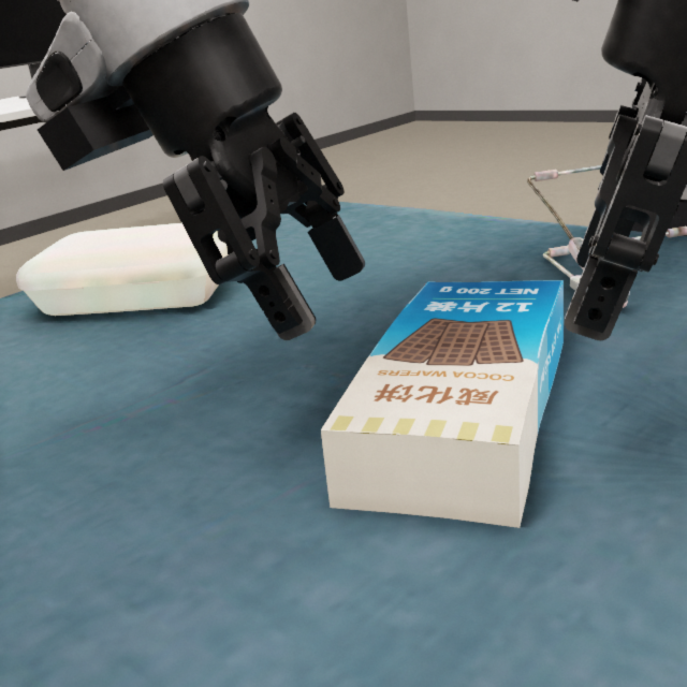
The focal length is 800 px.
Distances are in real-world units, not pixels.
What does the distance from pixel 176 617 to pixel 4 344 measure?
0.413 metres

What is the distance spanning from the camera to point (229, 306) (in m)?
0.696

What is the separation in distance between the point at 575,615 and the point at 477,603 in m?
0.039

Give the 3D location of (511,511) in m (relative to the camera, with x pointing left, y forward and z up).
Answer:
(-0.077, 0.368, -0.077)

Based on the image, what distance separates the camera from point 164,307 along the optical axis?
0.705 m

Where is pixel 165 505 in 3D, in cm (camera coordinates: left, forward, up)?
(9.4, 42.2, -8.5)

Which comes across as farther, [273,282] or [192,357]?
[192,357]

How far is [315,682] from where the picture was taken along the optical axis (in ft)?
0.986

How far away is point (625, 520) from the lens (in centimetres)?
36.7

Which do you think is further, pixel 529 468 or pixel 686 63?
pixel 529 468

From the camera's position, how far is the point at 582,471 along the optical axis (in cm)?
40.6

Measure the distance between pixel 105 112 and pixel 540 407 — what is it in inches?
11.57

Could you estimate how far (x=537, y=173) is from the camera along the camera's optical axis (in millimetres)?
686

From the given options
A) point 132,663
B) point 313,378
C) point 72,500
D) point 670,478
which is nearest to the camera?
point 132,663

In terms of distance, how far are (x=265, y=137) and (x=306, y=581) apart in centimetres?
24.5

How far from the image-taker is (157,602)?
0.352 m

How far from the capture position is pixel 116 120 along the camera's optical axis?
450 millimetres
